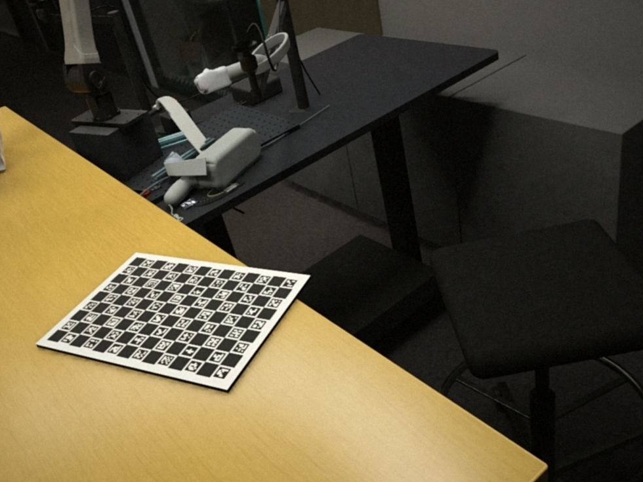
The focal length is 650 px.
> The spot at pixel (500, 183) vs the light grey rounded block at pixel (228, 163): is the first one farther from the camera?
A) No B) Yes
B
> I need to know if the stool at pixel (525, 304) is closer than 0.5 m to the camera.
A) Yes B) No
B
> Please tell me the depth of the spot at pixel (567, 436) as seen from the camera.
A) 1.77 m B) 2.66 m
A
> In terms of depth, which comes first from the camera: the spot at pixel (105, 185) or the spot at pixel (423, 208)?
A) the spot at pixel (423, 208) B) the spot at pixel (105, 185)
B
